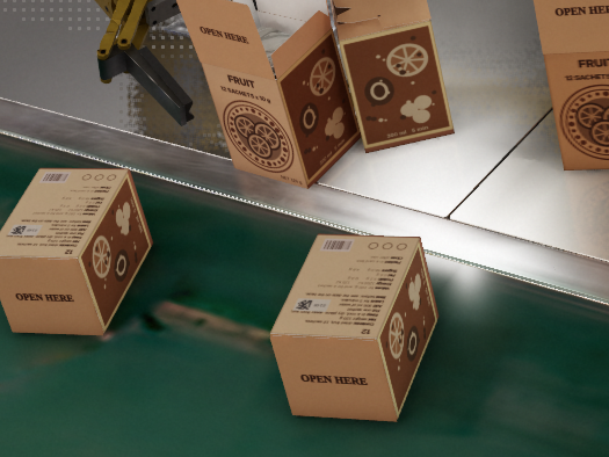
Taking depth into account, the closed tan box near [339, 354] and pixel [316, 174] are 0.28 m apart.
The closed tan box near [339, 354] lies at roughly 1.40 m from the camera.
A straight line from pixel [107, 78] to pixel [95, 270] would be 0.20 m long.
The camera is separated from pixel [107, 78] by 1.68 m.
Pixel [252, 6] appears at a camera distance of 1.66 m.
The range from the camera to pixel [33, 57] is 1.89 m.
